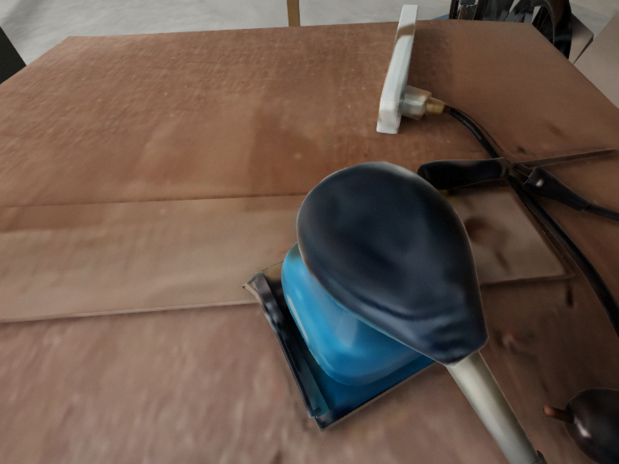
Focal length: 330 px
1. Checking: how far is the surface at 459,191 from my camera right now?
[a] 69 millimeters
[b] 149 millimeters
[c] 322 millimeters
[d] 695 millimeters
[c]
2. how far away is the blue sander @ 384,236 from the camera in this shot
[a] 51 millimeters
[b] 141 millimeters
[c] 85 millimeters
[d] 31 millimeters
[b]
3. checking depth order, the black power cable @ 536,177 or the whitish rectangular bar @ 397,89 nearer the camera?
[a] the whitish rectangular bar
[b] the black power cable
[b]
